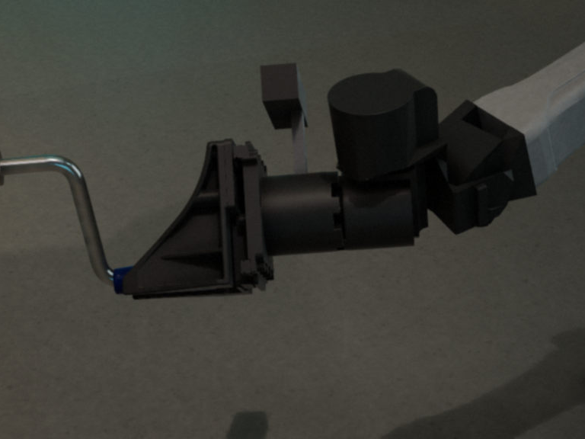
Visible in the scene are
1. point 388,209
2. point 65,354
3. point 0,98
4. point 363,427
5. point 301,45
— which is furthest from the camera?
point 301,45

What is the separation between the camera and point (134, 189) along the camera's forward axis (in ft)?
5.543

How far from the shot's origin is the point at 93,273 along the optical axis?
152.8cm

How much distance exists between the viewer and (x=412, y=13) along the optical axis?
215.1 centimetres

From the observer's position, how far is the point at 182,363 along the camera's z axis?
1.380 meters

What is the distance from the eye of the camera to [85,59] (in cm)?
203.1

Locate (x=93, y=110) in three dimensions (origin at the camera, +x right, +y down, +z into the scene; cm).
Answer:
(-28.3, -15.5, 188.4)

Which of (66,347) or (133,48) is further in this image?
(133,48)

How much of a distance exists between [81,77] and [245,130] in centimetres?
31.1

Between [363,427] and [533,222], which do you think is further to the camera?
[533,222]

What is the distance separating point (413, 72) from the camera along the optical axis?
196.3cm

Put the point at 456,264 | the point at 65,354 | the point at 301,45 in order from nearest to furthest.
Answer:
the point at 65,354 → the point at 456,264 → the point at 301,45

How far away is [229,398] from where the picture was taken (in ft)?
4.361

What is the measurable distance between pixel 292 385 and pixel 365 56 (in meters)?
0.794

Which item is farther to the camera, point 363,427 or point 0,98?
point 0,98

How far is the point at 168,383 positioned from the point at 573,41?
0.989 meters

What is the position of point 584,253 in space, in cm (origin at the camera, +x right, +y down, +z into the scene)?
(33.7, 3.9, 153.8)

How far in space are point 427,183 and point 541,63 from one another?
1.092 m

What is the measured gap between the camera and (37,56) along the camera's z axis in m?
2.047

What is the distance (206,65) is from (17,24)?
36.4 centimetres

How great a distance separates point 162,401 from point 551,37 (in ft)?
3.317

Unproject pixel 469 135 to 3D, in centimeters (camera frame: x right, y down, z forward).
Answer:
(12.7, -6.0, 95.3)

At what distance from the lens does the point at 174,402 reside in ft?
4.347
